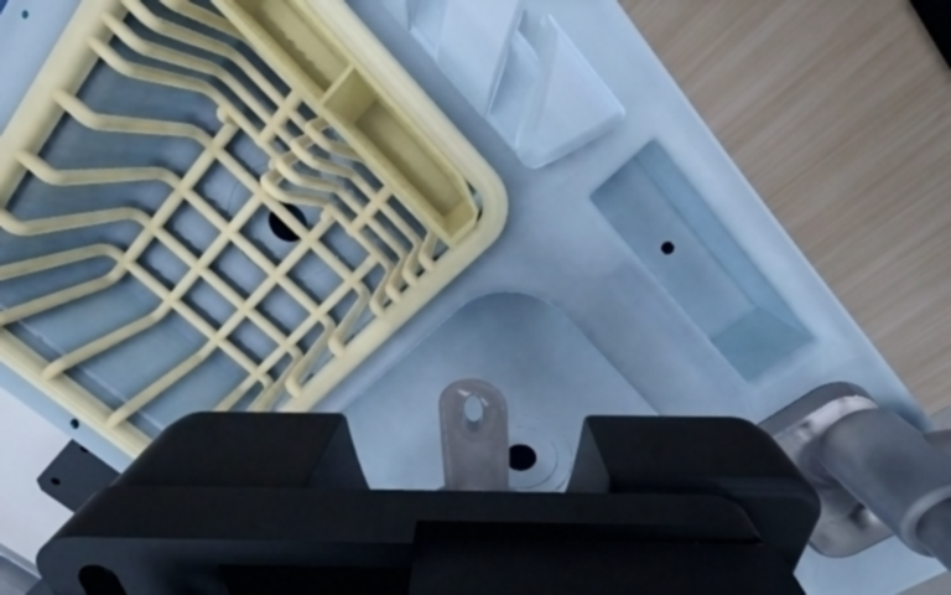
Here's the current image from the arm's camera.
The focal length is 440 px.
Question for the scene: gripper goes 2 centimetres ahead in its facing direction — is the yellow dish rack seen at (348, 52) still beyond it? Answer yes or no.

Yes

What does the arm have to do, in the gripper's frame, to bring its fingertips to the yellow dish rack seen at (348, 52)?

Left 0.04 metres, up 0.14 metres, forward 0.04 metres

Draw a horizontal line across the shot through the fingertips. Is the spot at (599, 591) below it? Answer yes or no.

Yes

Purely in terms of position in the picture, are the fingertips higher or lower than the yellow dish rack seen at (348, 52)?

Lower

